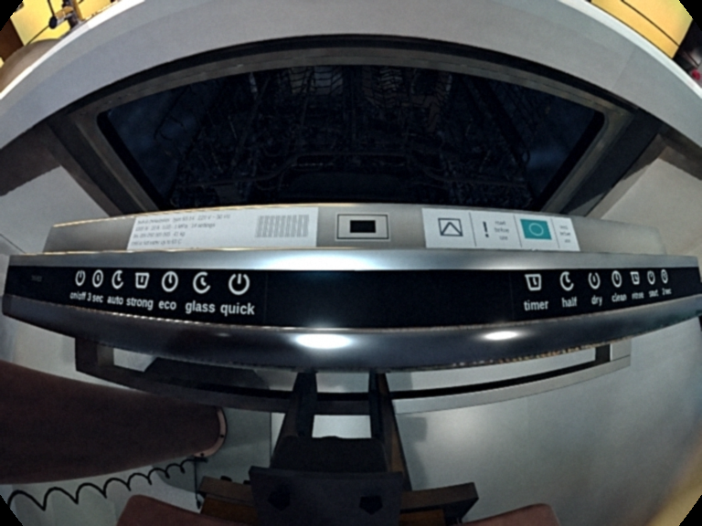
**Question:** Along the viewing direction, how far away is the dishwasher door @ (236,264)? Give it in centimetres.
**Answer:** 11.6

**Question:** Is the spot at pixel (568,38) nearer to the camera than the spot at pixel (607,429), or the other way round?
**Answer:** spot at pixel (568,38)

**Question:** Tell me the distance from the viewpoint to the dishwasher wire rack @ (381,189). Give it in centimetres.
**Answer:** 39.1

